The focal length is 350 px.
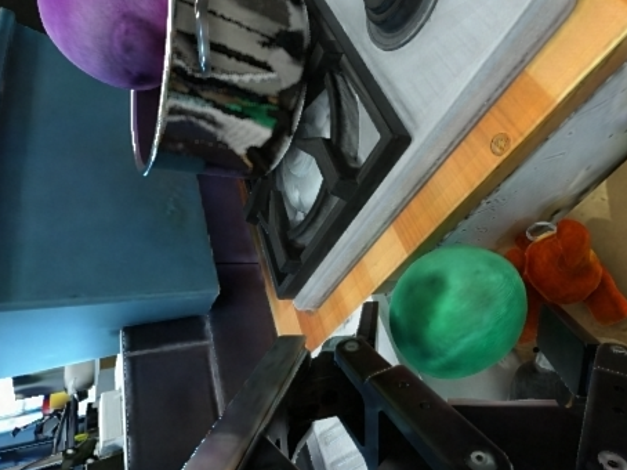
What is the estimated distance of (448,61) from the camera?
132mm

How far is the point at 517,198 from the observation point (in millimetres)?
149

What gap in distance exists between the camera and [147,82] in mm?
225

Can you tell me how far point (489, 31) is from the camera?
116mm

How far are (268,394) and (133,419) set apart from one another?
0.17 metres

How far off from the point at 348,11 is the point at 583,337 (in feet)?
0.65

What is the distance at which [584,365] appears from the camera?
101 millimetres

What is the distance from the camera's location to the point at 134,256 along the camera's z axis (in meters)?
0.24

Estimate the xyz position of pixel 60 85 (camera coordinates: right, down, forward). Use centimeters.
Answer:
(-17.4, -10.8, 31.1)

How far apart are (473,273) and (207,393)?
0.19 m

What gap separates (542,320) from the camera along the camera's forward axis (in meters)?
0.13

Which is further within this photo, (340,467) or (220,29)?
(340,467)

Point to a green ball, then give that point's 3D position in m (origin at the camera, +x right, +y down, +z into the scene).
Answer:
(445,318), at (0.053, 0.033, 0.126)

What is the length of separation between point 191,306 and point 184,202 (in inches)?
3.21

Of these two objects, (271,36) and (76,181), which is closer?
(271,36)

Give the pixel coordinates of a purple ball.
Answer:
[124, 31]

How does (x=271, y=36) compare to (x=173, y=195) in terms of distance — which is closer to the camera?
(x=271, y=36)

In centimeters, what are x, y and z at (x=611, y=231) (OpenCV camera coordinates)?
(15.8, -0.2, 15.2)

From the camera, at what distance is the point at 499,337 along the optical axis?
0.12m
